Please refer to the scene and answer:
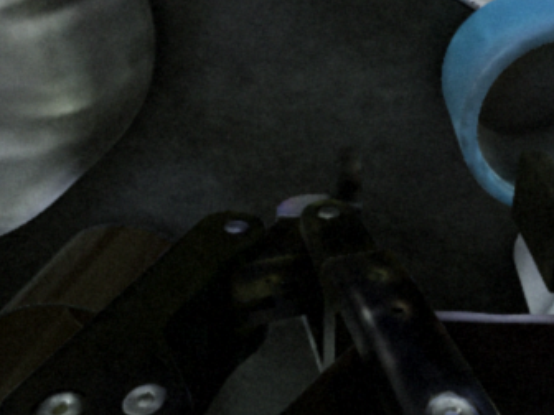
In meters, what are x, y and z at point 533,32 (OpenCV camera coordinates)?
(0.097, -0.066, 0.204)

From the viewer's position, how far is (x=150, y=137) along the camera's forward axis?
1.133ft

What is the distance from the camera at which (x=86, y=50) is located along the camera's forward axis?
0.235 meters

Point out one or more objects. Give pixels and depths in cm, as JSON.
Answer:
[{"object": "blue mug", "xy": [543, 71], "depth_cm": 28.3}]

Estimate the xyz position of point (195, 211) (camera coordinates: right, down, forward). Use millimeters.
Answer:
(-48, 1, 366)

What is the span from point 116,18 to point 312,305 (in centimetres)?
18.7

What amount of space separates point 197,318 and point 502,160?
207mm

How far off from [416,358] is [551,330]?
2.9 centimetres

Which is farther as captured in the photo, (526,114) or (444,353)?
(526,114)

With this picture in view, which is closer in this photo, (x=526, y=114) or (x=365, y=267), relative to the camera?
(x=365, y=267)

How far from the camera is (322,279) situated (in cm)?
10.4

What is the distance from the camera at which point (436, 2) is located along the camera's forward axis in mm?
282

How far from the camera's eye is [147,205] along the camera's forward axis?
36.8 cm

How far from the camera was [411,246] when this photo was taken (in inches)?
13.99

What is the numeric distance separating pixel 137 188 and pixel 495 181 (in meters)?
0.216

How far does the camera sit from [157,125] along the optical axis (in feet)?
1.119

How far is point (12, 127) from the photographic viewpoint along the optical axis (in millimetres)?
225
